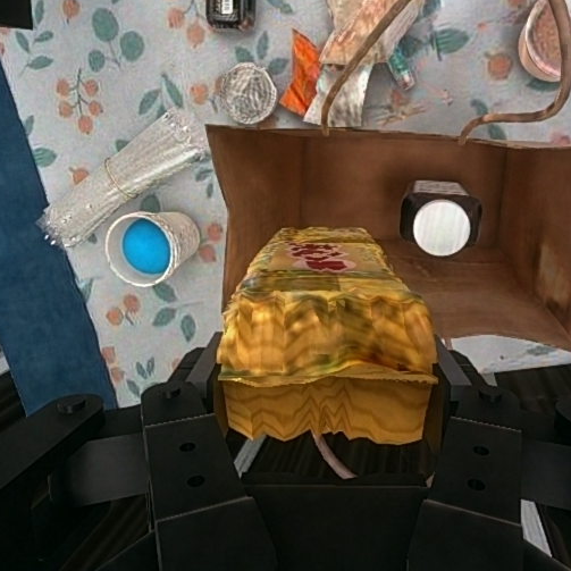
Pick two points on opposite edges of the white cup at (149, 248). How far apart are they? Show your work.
True size ≈ 9.6 cm
Endpoints: (104, 247), (196, 250)
Size in the image = √((196 - 104)² + (250 - 247)²) = 92 px
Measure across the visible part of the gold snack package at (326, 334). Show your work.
True size ≈ 5.5 cm
Endpoints: (223, 331), (434, 338)
Size in the image = √((434 - 223)² + (338 - 331)²) = 211 px
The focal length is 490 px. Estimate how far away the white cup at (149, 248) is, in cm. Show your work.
Distance from the camera = focal length × true size / size in the image = 490 × 9.6 / 92 = 51.1 cm
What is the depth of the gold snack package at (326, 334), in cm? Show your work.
Distance from the camera = focal length × true size / size in the image = 490 × 5.5 / 211 = 12.8 cm
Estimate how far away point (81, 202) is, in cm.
53.6
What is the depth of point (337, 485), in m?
0.080
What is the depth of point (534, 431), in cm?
10.2
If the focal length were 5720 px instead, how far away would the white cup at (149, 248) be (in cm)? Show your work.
Distance from the camera = focal length × true size / size in the image = 5720 × 9.6 / 92 = 596.9 cm
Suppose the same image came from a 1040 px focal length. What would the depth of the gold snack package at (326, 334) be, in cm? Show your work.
Distance from the camera = focal length × true size / size in the image = 1040 × 5.5 / 211 = 27.1 cm
